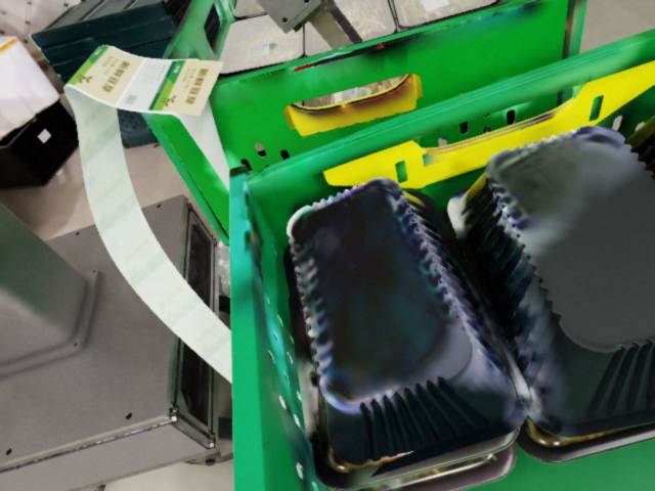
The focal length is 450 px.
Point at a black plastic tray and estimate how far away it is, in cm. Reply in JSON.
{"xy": [594, 356], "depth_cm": 20.9}
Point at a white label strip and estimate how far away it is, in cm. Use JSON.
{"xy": [108, 208], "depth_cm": 52.6}
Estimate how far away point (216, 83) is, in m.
0.418
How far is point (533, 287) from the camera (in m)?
0.242
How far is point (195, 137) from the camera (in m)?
0.413
